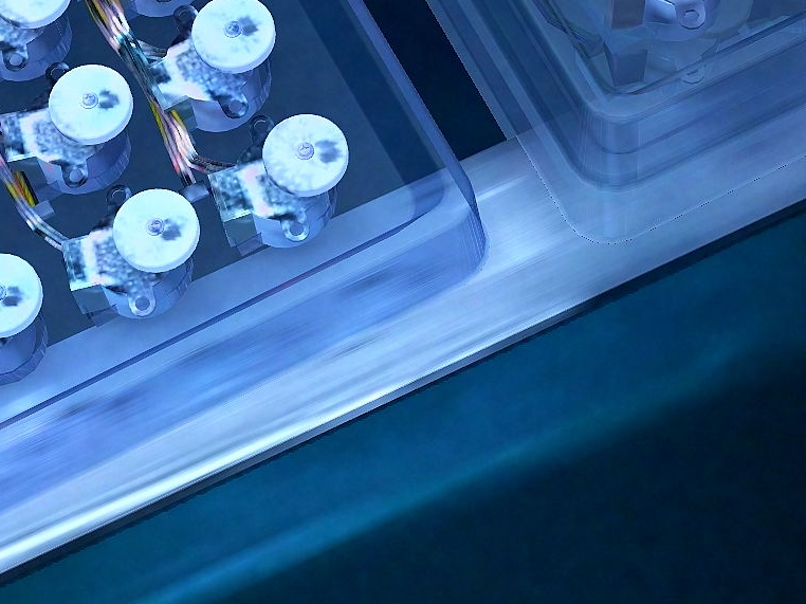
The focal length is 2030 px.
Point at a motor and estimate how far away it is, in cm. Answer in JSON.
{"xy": [216, 42], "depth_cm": 53.2}
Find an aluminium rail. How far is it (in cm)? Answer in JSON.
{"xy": [528, 259], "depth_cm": 53.6}
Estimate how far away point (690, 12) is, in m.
0.499
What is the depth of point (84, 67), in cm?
53.3
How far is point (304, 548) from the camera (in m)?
0.521
